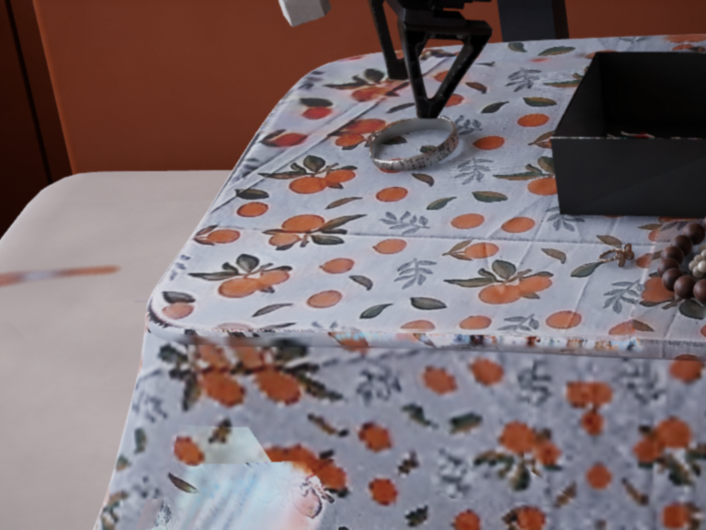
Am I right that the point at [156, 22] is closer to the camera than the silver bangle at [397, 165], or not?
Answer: no
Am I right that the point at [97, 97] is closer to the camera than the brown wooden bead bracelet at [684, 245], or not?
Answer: no
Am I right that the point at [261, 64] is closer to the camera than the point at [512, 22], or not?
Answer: no
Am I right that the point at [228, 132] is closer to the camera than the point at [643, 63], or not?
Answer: no
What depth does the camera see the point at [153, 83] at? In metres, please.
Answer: roughly 2.54 metres
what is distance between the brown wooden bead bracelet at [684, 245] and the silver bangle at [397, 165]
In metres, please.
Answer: roughly 0.26 metres
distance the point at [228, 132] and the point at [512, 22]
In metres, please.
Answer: roughly 0.53 metres
